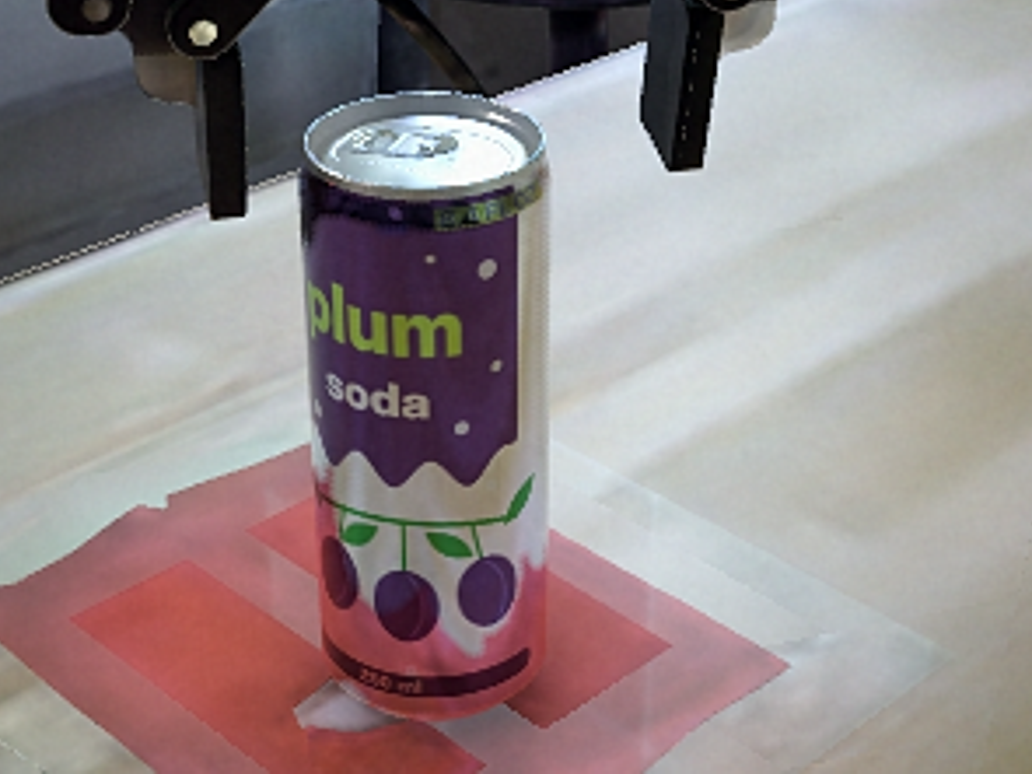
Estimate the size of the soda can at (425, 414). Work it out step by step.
Real size: about 14.0 cm
Endpoints: (425, 91), (425, 721)
Size in the image = 721 - 91 = 630 px
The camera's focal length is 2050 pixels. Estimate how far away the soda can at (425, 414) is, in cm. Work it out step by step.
Depth = focal length * real size / size in the image = 2050 * 14.0 / 630 = 45.6 cm
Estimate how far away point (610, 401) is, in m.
0.601
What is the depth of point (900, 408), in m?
0.596
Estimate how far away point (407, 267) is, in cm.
41.0
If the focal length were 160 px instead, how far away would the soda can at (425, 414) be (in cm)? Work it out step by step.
Depth = focal length * real size / size in the image = 160 * 14.0 / 630 = 3.6 cm
